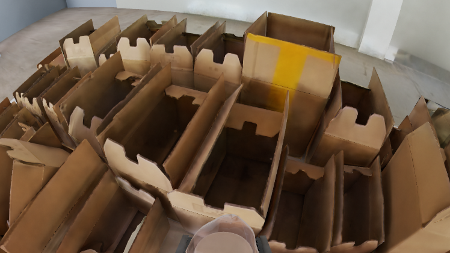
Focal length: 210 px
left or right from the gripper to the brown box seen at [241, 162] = right
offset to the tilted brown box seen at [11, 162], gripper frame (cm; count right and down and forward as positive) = -33.4, 1.2, 9.3
